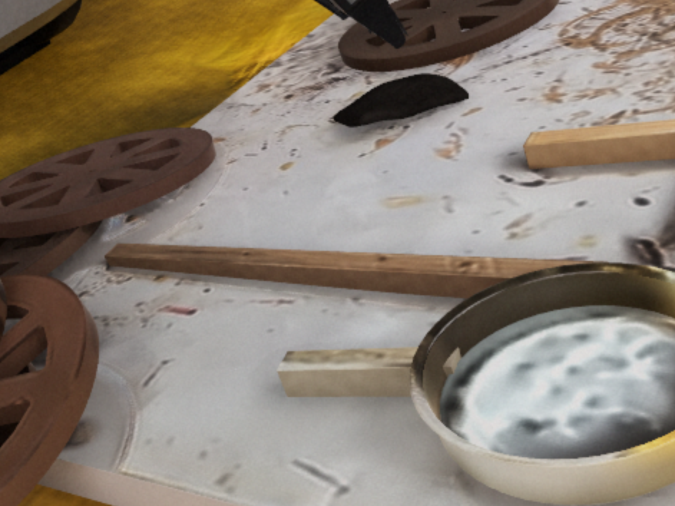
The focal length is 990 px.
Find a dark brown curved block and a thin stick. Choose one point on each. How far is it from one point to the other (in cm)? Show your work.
Dark brown curved block: at (444, 89), depth ≈ 47.9 cm
Thin stick: at (429, 280), depth ≈ 32.9 cm
Difference across the image ≈ 8.4 cm
Depth difference = 47.9 - 32.9 = 15.0 cm
Distance = √(difference across the image² + depth difference²) = √(8.4² + 15.0²) = 17.2 cm
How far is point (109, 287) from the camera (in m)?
0.427
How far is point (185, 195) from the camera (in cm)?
48.5
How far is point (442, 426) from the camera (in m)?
0.243
